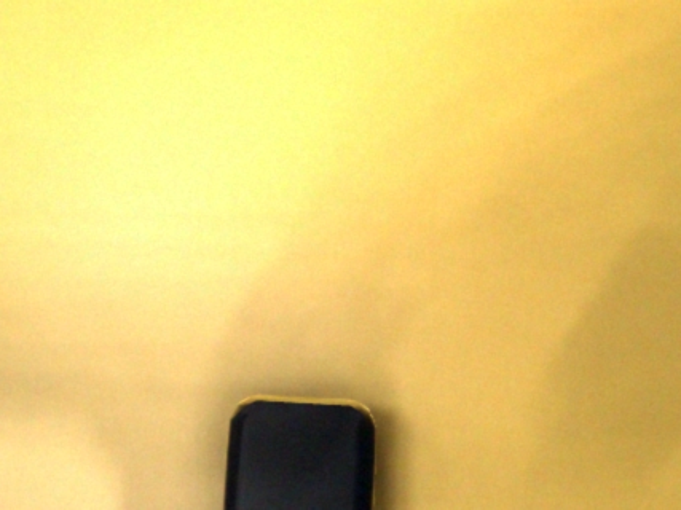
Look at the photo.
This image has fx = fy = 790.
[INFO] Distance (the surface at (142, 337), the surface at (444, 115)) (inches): 2.0
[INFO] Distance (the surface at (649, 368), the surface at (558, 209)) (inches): 1.0
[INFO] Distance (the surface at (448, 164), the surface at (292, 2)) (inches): 1.2
